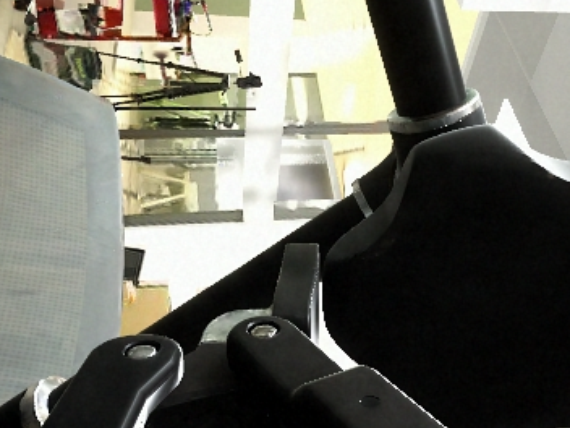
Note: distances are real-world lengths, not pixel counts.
Prompt: How far do you reckon point column 420, row 398 is from point column 494, row 289?
Response: 0.029 m

Prompt: Checking: how far is point column 481, row 174 from my camera right now?
Response: 0.134 m

Prompt: point column 468, row 308 further from lens than point column 232, row 385
Write 1 for yes and 0 for no.
Response: 1

Prompt: Can you tell how far point column 140, row 412 is from the camera?
Response: 0.100 m

Prompt: what is distance of point column 370, row 331 to the camera
Response: 0.148 m

Prompt: dist point column 468, row 308 to point column 140, row 412?
Response: 0.071 m

Prompt: What's the camera's distance to point column 494, row 289?
Response: 0.141 m

Prompt: What's the depth to point column 420, row 398?
Response: 0.152 m

